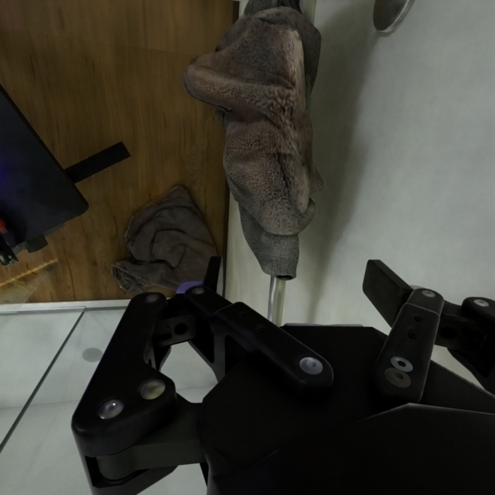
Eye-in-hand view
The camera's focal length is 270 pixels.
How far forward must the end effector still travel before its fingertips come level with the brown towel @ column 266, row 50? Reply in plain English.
Roughly 4.2 in ahead of the tips.
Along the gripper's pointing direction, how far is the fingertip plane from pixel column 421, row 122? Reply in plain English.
About 2.8 in, forward only.
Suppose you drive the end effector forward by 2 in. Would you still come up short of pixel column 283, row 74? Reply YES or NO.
YES.
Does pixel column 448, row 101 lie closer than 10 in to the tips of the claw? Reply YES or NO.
YES.
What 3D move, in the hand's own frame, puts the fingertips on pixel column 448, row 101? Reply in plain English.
The fingertips will meet pixel column 448, row 101 after a gripper-frame move of 4.5 in to the right, 3.9 in up and 2.1 in forward.
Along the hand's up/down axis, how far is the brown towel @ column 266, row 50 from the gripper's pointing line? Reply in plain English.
Go 5.6 in up.
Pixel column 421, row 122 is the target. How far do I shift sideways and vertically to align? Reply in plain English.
Move 4.3 in to the right and 3.4 in up to align with pixel column 421, row 122.
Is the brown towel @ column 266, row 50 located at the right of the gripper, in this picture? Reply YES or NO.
NO.
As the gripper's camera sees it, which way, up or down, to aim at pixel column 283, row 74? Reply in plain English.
Head up to aim at pixel column 283, row 74.
